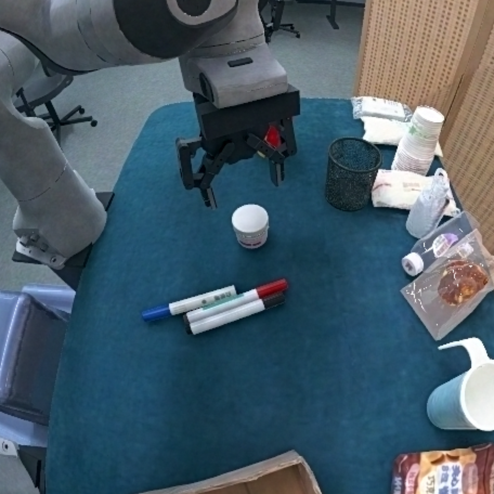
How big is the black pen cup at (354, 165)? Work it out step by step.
Physical size ≈ 12.9 cm
Edge pixels: (350, 212), (357, 137)
Size in the image = √((357 - 350)² + (212 - 137)²) = 75 px
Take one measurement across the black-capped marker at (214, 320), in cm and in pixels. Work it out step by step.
Physical size ≈ 11.1 cm
Edge pixels: (186, 331), (263, 304)
Size in the image = √((263 - 186)² + (331 - 304)²) = 82 px
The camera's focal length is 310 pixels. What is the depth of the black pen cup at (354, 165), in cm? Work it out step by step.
Depth = focal length · physical size / size in the image = 310 · 12.9 / 75 = 53.3 cm
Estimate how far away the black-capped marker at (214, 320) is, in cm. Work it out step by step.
Depth = focal length · physical size / size in the image = 310 · 11.1 / 82 = 42.0 cm
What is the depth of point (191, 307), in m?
0.41
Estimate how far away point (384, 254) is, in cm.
47.4
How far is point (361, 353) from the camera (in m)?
0.38
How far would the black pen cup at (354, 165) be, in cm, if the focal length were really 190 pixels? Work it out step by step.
Depth = focal length · physical size / size in the image = 190 · 12.9 / 75 = 32.7 cm
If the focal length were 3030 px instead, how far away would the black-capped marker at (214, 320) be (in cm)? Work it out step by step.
Depth = focal length · physical size / size in the image = 3030 · 11.1 / 82 = 410.2 cm
